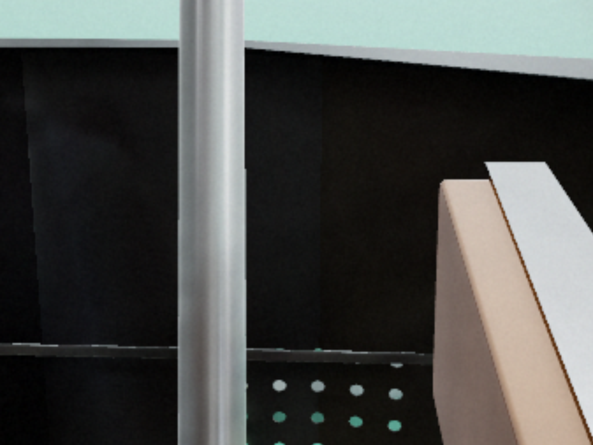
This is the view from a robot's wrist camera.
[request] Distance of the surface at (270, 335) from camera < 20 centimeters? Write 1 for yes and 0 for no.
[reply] 0
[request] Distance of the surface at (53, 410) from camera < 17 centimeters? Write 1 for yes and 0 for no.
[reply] 0
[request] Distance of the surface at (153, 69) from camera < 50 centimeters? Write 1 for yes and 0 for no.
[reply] 1
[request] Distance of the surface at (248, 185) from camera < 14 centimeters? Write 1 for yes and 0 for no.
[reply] 0
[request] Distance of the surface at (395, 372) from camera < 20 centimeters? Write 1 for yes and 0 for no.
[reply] 0
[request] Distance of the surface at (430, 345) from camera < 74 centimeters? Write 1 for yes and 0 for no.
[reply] 1
